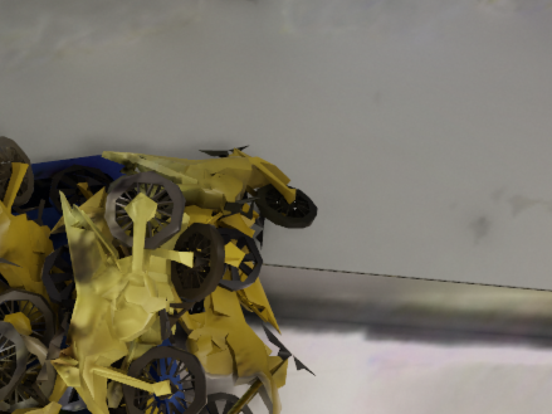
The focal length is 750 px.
The distance between the camera and the motorcycle at column 240, row 355 comes out to 406mm.
The distance between the camera and the surface at column 137, row 213 comes out to 353mm.
The distance between the camera and the surface at column 402, row 361 comes out to 489mm.
The distance between the camera and the surface at column 447, row 125 comes out to 579mm.
The distance between the camera and the surface at column 82, row 82 comes out to 536mm.
The distance between the camera and the surface at column 164, row 384 comes out to 326mm.
